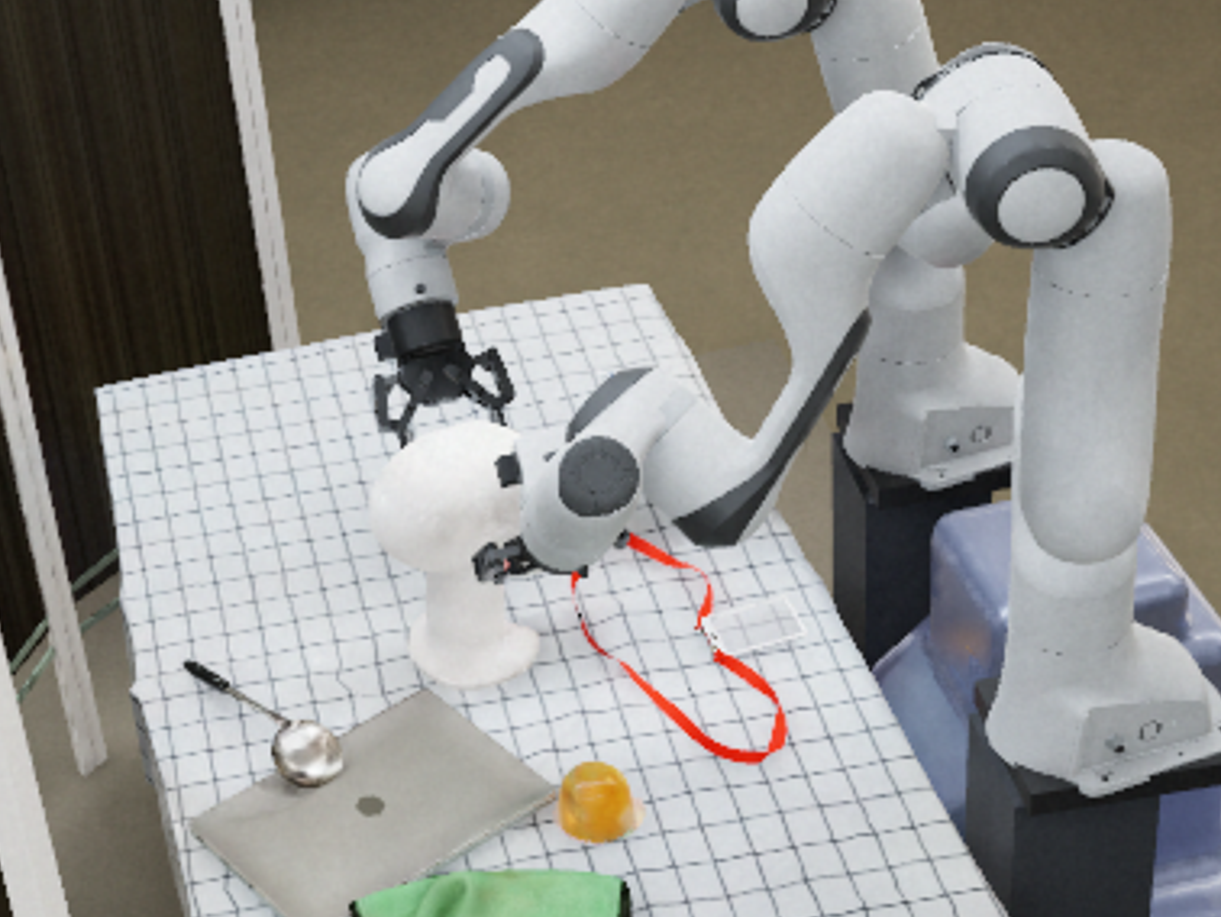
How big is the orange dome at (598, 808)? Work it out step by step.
Real size: about 8.3 cm
Edge pixels: (565, 774), (626, 836)
Size in the image = sqrt((626 - 565)^2 + (836 - 774)^2) = 87 px
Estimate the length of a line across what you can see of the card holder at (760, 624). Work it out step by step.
Real size: about 10.0 cm
Edge pixels: (707, 640), (797, 614)
Size in the image = sqrt((797 - 707)^2 + (640 - 614)^2) = 94 px
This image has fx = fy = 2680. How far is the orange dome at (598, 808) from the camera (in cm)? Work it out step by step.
Depth = focal length * real size / size in the image = 2680 * 8.3 / 87 = 255.7 cm
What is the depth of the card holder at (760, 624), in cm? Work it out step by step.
Depth = focal length * real size / size in the image = 2680 * 10.0 / 94 = 285.1 cm
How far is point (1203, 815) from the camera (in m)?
2.875
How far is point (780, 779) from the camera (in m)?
2.607
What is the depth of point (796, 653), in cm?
275.4
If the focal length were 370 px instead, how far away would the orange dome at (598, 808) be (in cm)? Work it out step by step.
Depth = focal length * real size / size in the image = 370 * 8.3 / 87 = 35.3 cm
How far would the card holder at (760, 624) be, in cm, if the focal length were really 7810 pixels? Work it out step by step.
Depth = focal length * real size / size in the image = 7810 * 10.0 / 94 = 830.9 cm
